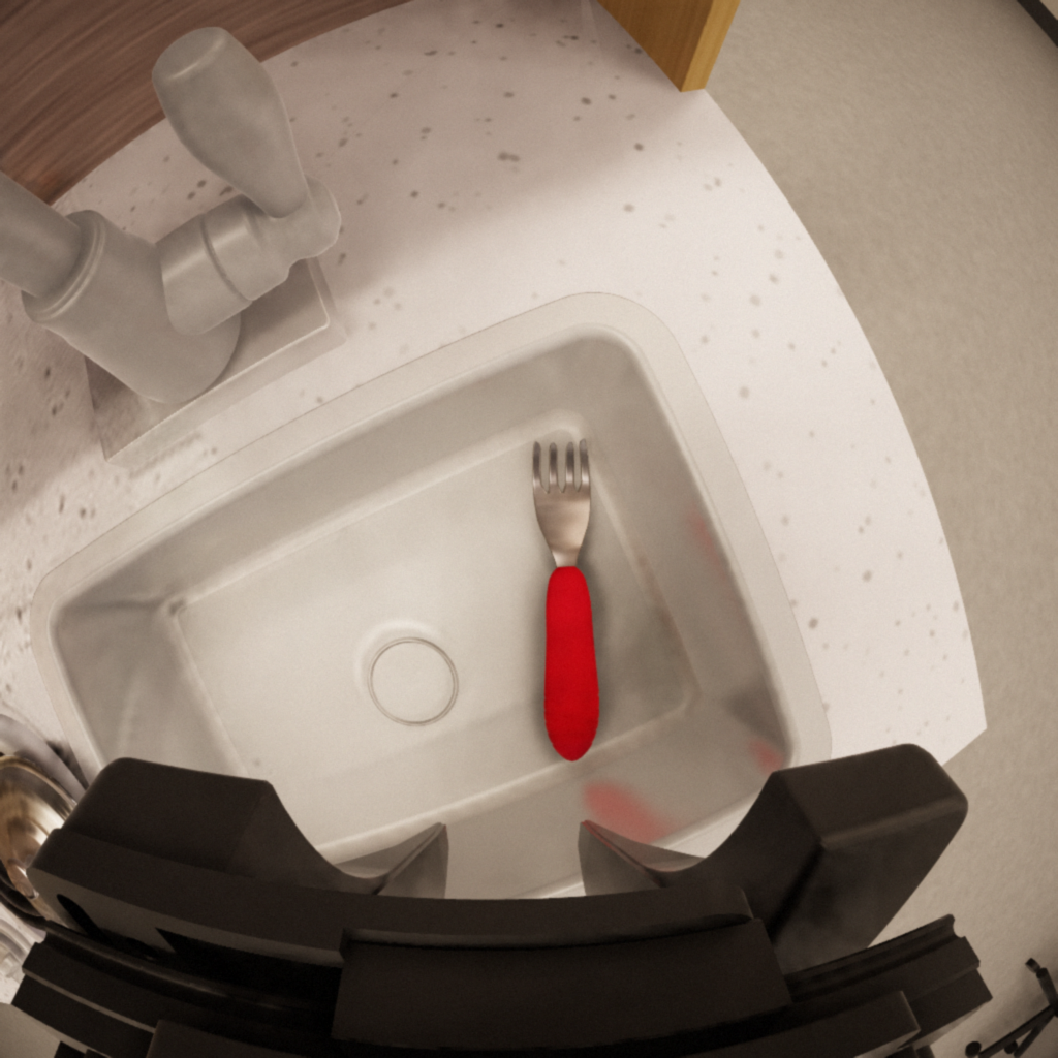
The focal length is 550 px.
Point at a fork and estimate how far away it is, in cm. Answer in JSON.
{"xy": [572, 617], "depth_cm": 20.8}
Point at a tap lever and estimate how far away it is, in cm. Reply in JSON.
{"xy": [234, 131], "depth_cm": 7.2}
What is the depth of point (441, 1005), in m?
0.025
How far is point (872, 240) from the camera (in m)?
0.788
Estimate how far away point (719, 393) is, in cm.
15.8
